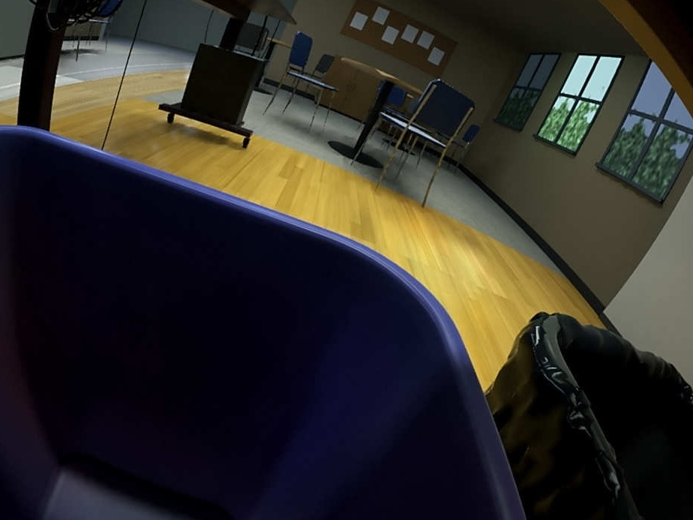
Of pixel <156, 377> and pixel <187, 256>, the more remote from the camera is pixel <156, 377>.
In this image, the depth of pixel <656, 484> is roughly 0.27 m.
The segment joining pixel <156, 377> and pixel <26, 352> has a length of 0.17 m.
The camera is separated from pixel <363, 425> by 0.20 m.
